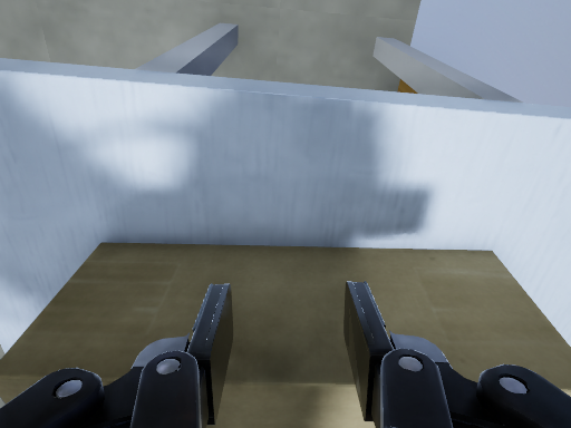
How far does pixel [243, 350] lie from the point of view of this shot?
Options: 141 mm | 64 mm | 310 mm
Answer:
141 mm
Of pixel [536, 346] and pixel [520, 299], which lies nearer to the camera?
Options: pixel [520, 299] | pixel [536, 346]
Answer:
pixel [536, 346]
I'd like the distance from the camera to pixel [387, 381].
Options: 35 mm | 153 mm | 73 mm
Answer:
73 mm
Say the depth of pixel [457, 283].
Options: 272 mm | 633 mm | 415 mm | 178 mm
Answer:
178 mm
